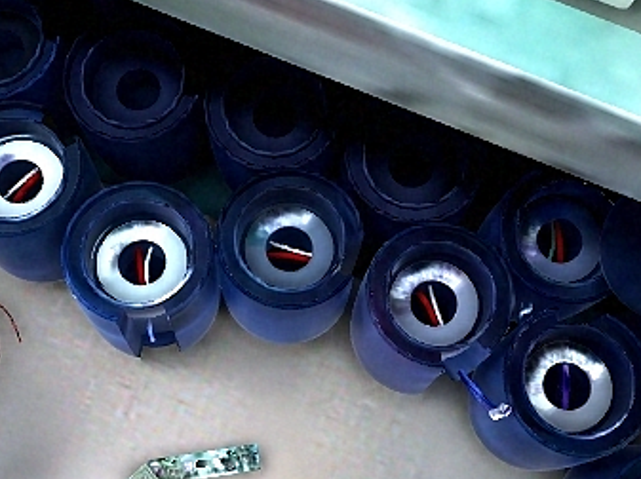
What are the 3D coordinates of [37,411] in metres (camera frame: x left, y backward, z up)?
(0.192, -0.651, -0.117)

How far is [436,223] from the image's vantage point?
0.58m

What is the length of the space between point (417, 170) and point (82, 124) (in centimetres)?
22.1

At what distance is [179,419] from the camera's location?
65.2 centimetres

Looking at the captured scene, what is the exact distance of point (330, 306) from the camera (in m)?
0.58

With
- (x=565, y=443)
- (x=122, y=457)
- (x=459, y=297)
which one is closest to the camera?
(x=565, y=443)

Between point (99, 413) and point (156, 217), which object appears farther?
point (99, 413)

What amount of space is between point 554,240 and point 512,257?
42 mm

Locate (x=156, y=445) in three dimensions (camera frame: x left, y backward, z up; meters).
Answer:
(0.110, -0.648, -0.139)

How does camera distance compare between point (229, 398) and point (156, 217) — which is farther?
point (229, 398)

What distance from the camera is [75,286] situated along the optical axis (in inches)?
22.03

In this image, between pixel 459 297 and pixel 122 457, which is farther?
pixel 122 457

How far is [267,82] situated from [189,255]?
0.421 ft

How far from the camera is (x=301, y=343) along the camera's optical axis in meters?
0.67

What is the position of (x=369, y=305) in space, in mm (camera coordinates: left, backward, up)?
(-29, -559, -38)

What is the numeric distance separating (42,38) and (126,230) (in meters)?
0.14

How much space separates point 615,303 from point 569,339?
124 millimetres

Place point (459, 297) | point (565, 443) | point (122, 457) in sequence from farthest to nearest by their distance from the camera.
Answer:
point (122, 457)
point (459, 297)
point (565, 443)

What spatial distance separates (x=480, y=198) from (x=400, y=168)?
3.45 inches

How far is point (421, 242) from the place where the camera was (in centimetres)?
57.6

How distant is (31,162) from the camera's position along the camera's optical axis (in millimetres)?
604

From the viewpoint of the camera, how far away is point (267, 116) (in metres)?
0.66

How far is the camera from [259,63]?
2.018ft
